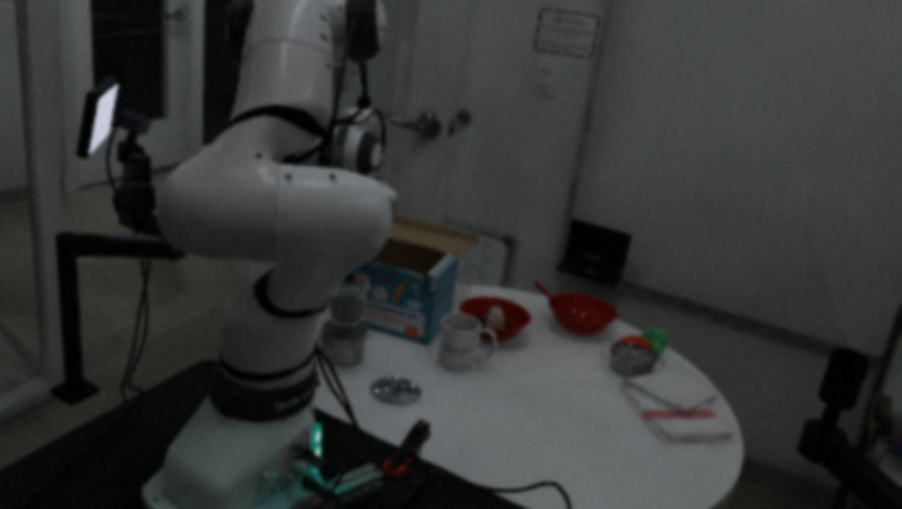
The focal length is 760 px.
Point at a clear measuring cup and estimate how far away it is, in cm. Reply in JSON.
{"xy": [349, 300], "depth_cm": 148.7}
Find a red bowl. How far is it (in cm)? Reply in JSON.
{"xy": [589, 306], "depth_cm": 184.8}
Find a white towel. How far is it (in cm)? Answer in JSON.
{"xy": [683, 397], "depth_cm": 151.2}
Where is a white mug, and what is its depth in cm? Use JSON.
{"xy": [452, 345], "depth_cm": 154.7}
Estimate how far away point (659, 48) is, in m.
2.288
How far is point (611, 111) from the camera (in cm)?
240.9
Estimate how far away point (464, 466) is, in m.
1.281
